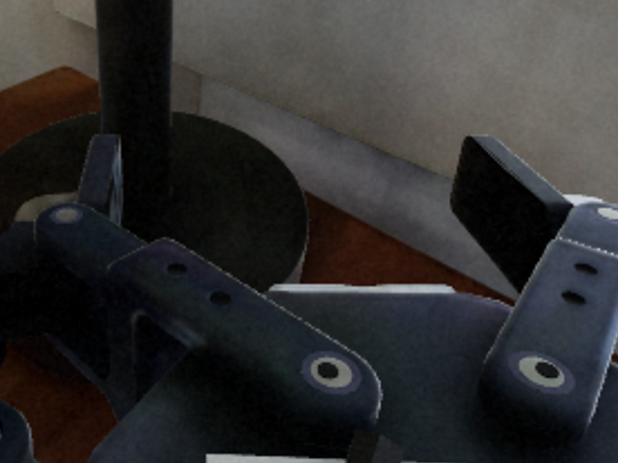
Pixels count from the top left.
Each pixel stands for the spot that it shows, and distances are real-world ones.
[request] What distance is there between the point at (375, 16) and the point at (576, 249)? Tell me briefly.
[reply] It comes to 23.1 centimeters.
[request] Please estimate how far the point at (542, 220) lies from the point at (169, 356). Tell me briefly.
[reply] Roughly 8.0 centimeters.
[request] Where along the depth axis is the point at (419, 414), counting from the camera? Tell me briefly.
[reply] Roughly 8.7 centimeters from the viewpoint.
